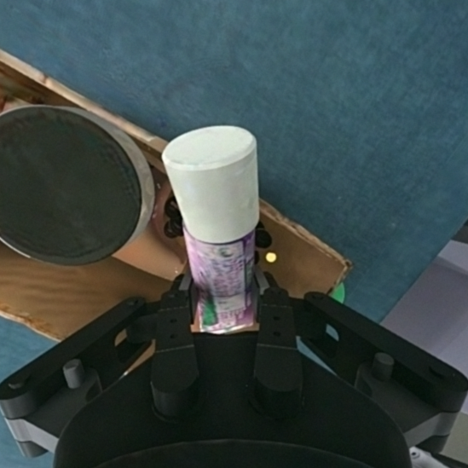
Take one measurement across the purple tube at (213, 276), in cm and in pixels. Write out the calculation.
Physical size ≈ 3.4 cm
Edges: (192, 276), (253, 276)
Apparent size = 253 − 192 = 61 px
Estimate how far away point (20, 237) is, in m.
0.099
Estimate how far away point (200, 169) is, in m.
0.071
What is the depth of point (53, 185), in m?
0.096
